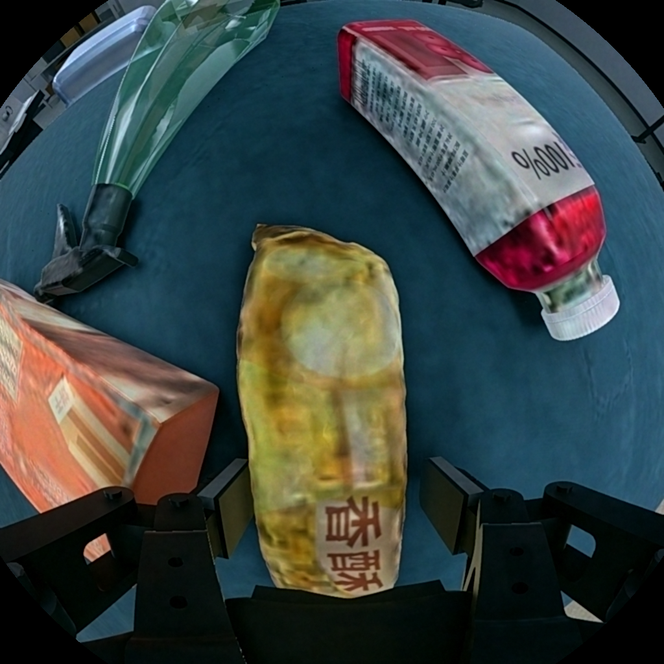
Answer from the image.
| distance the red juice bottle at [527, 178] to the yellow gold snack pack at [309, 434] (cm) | 10.7 |
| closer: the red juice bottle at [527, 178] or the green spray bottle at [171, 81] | red juice bottle |
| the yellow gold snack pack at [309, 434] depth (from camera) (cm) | 7.7 |
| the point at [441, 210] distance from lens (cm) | 12.2 |
